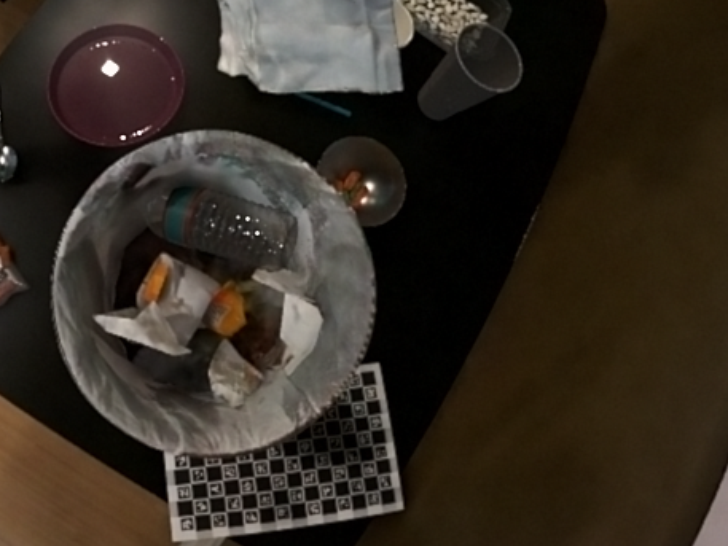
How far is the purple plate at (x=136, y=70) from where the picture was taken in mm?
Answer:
Around 741 millimetres.
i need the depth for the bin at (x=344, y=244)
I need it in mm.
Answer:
Around 524 millimetres.
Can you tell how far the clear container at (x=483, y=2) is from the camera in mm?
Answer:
Around 904 millimetres.
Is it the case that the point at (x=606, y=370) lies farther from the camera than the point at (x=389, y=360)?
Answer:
No.
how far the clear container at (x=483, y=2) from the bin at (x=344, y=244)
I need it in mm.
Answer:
Around 607 millimetres.
